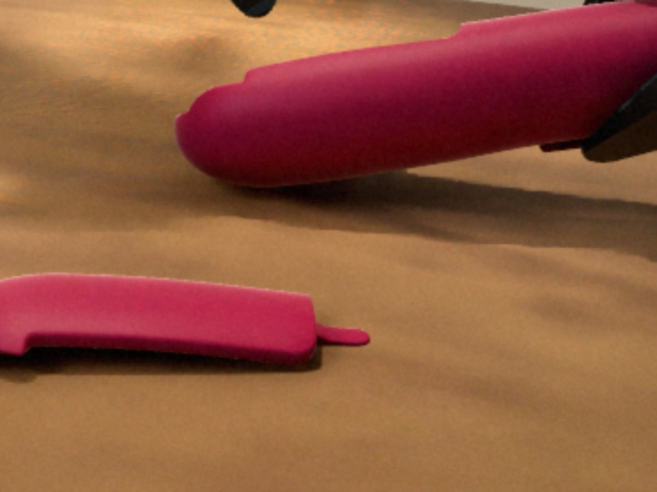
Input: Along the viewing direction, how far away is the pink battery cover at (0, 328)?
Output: 182 mm
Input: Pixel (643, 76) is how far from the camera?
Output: 234 mm
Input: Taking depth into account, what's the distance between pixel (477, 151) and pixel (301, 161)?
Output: 36 mm
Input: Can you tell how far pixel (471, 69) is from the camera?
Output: 237 mm
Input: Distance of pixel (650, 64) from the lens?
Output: 234 mm
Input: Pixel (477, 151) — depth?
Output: 247 mm
